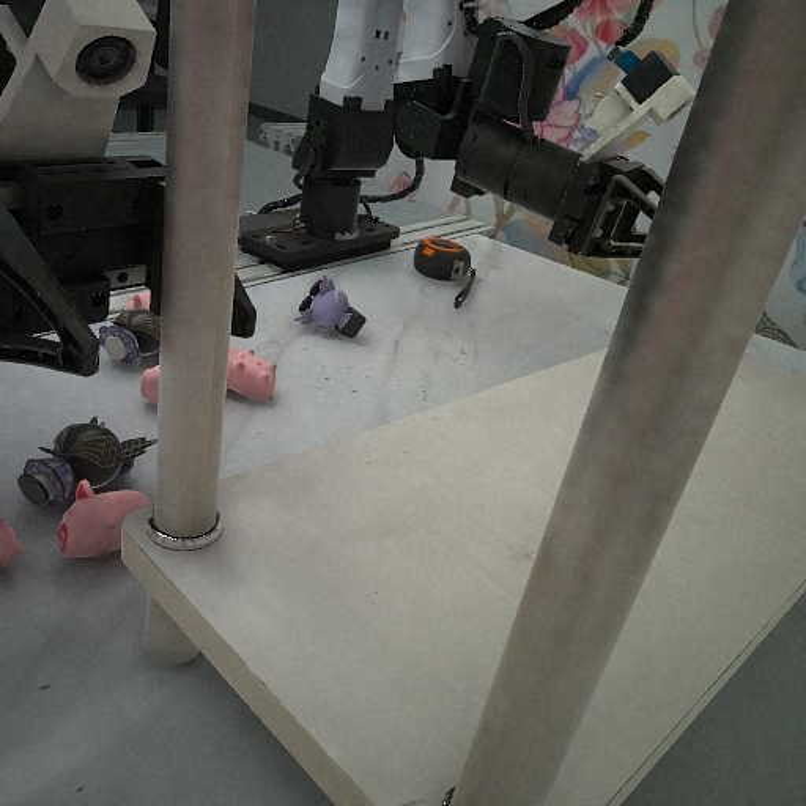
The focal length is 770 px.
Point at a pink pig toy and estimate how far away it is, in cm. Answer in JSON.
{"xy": [81, 526], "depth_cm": 35.7}
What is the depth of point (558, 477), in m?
0.390
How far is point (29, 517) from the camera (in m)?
0.391
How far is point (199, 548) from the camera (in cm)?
29.6
